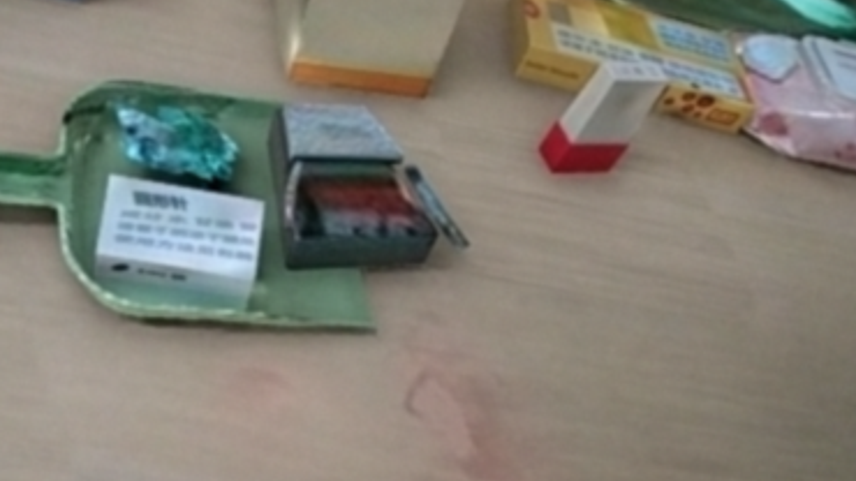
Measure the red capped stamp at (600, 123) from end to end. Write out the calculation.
Physical size ≈ 7.0 cm
Edges: (561, 173), (649, 62)
Apparent size = sqrt((649 - 561)^2 + (173 - 62)^2) = 142 px
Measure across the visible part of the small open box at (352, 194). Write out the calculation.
Physical size ≈ 7.4 cm
Edges: (348, 106), (356, 267)
Apparent size = sqrt((356 - 348)^2 + (267 - 106)^2) = 161 px
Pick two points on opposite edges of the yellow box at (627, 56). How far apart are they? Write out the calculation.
Physical size ≈ 15.2 cm
Edges: (509, 22), (753, 92)
Apparent size = sqrt((753 - 509)^2 + (92 - 22)^2) = 254 px
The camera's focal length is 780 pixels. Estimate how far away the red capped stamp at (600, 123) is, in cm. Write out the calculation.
Depth = focal length * physical size / apparent size = 780 * 7.0 / 142 = 38.5 cm
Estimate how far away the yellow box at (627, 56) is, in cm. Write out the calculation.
Depth = focal length * physical size / apparent size = 780 * 15.2 / 254 = 46.7 cm
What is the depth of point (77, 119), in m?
0.32
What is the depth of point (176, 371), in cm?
28.1
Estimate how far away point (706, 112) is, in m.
0.47
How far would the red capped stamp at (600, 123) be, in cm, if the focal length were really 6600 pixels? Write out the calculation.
Depth = focal length * physical size / apparent size = 6600 * 7.0 / 142 = 325.4 cm
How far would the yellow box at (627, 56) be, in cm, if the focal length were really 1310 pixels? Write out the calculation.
Depth = focal length * physical size / apparent size = 1310 * 15.2 / 254 = 78.4 cm
